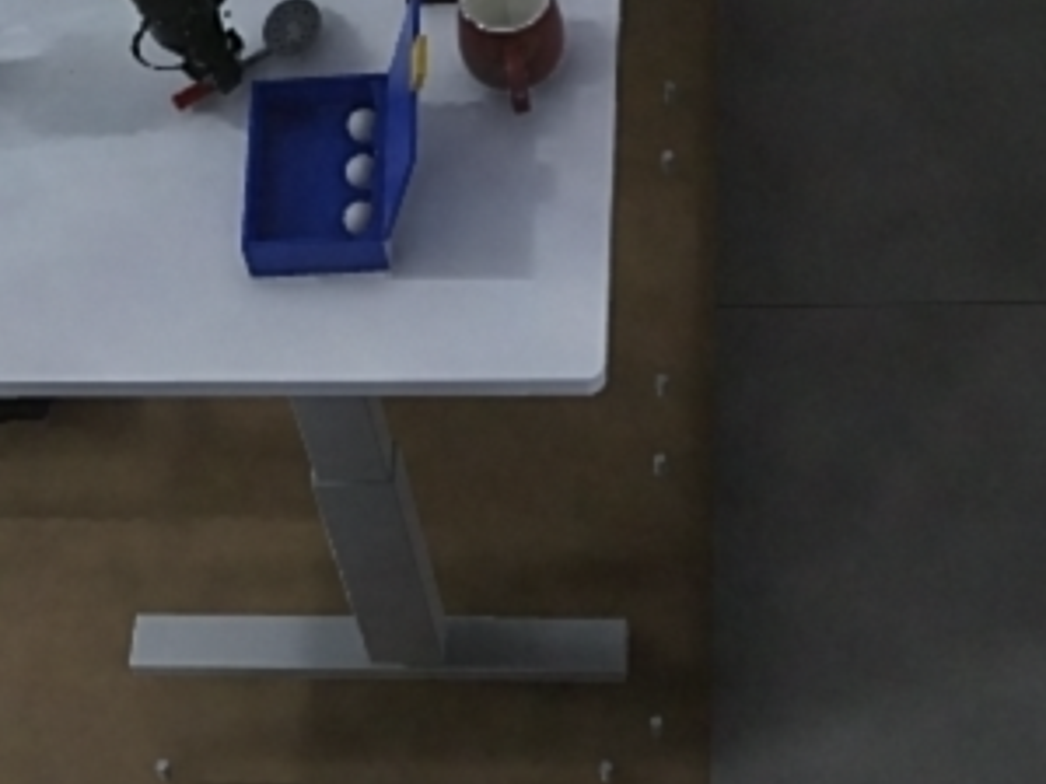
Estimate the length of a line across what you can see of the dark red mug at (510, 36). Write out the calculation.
Physical size ≈ 9.1 cm
Opposite edges: (459, 36), (565, 36)
Size in the image = 565 - 459 = 106 px
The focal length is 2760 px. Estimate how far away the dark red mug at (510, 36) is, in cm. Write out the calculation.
Depth = focal length · physical size / size in the image = 2760 · 9.1 / 106 = 236.9 cm
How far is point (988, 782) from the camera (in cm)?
278.4
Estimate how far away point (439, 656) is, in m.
2.890
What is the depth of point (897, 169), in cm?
317.8
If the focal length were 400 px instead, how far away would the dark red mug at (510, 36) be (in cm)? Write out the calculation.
Depth = focal length · physical size / size in the image = 400 · 9.1 / 106 = 34.3 cm
